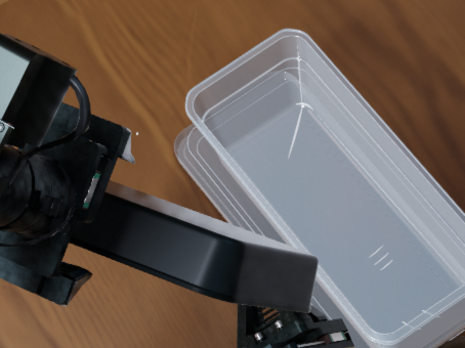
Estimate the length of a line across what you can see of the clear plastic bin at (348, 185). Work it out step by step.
Physical span ≈ 31.8 cm
Edges: (230, 62), (455, 325)
Span in pixels = √((455 − 230)² + (325 − 62)²) = 346 px
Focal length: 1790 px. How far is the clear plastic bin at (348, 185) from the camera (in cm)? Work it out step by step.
Depth = focal length × physical span ÷ span in pixels = 1790 × 31.8 ÷ 346 = 164.5 cm
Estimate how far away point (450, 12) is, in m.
1.755
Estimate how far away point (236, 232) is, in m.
1.394
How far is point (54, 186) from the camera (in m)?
1.254
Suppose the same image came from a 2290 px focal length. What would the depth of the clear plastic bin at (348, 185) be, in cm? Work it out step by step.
Depth = focal length × physical span ÷ span in pixels = 2290 × 31.8 ÷ 346 = 210.5 cm
